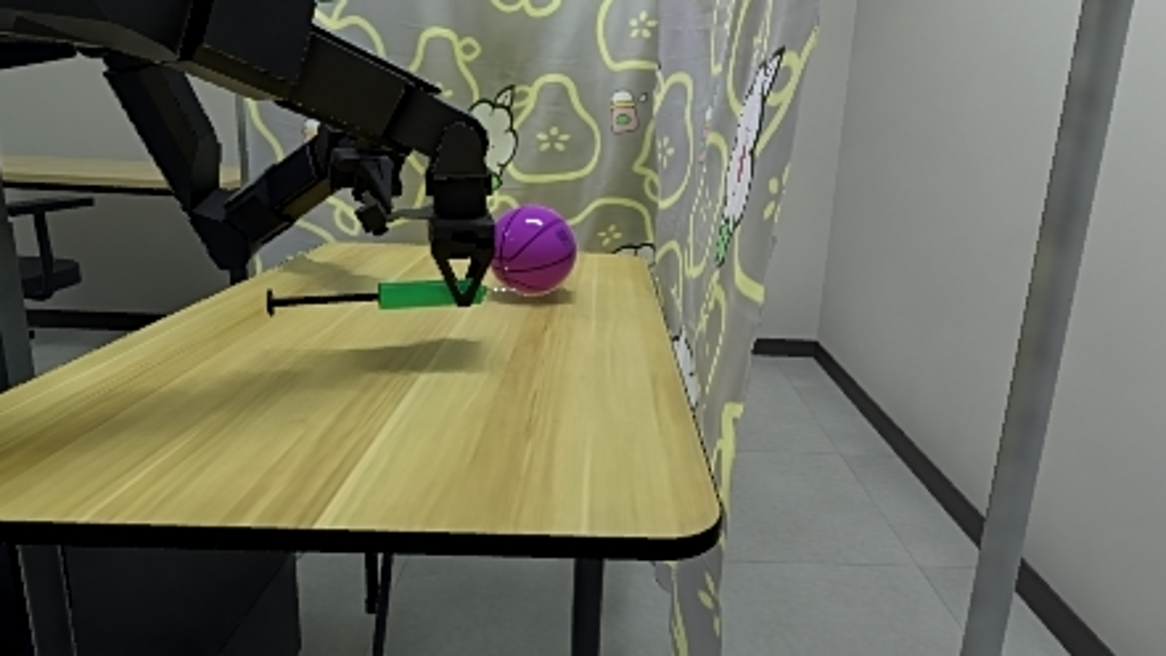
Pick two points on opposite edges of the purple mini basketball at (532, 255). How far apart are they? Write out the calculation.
True size ≈ 12.6 cm
Endpoints: (532, 206), (532, 295)
Size in the image = 295 - 206 = 89 px
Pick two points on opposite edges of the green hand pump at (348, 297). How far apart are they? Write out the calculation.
True size ≈ 18.4 cm
Endpoints: (267, 302), (449, 292)
Size in the image = √((449 - 267)² + (302 - 292)²) = 182 px
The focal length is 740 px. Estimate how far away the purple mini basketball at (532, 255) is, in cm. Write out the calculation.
Depth = focal length · true size / size in the image = 740 · 12.6 / 89 = 104.8 cm
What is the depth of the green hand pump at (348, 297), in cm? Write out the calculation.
Depth = focal length · true size / size in the image = 740 · 18.4 / 182 = 74.8 cm
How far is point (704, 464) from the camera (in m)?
0.587
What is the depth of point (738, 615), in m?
1.558
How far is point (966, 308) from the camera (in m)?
1.986
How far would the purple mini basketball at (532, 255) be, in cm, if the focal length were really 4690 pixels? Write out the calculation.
Depth = focal length · true size / size in the image = 4690 · 12.6 / 89 = 664.0 cm
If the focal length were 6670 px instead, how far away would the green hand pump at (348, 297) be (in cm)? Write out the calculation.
Depth = focal length · true size / size in the image = 6670 · 18.4 / 182 = 674.3 cm
